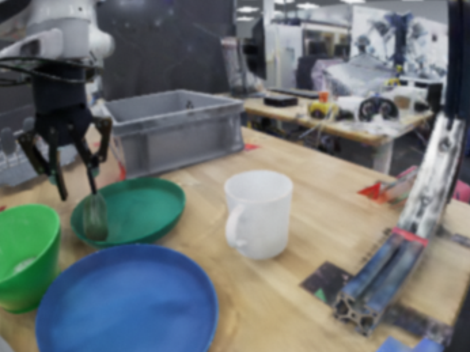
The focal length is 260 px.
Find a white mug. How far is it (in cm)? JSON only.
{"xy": [261, 214], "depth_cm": 24.3}
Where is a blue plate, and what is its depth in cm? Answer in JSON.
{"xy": [125, 296], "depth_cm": 20.4}
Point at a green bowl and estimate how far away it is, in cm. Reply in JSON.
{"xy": [16, 291], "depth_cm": 13.0}
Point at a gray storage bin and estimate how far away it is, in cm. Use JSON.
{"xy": [166, 136], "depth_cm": 47.8}
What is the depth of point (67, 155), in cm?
53.2
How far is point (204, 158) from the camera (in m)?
0.535
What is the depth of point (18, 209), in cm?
22.5
